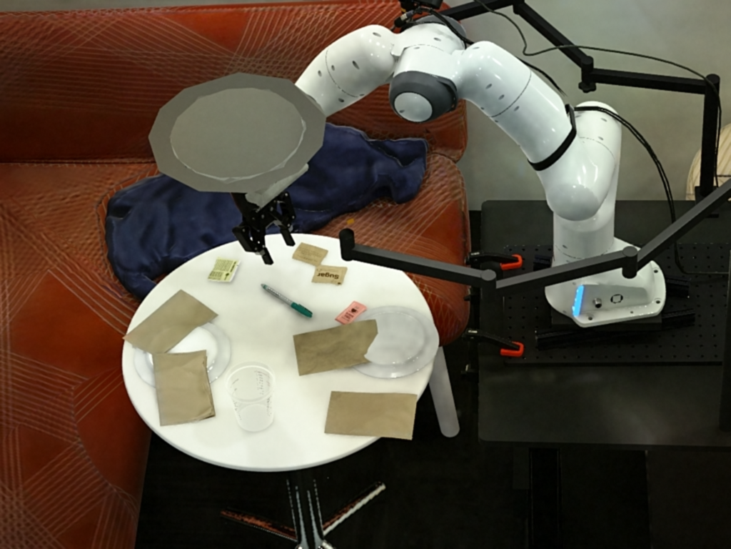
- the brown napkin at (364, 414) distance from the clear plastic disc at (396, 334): 0.7 feet
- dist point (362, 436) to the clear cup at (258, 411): 0.7 feet
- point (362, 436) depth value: 14.5 feet
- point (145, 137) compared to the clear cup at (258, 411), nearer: the clear cup at (258, 411)
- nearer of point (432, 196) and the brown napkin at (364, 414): the brown napkin at (364, 414)
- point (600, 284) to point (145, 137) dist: 4.6 feet
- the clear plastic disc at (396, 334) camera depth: 15.0 feet
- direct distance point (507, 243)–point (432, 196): 2.0 feet
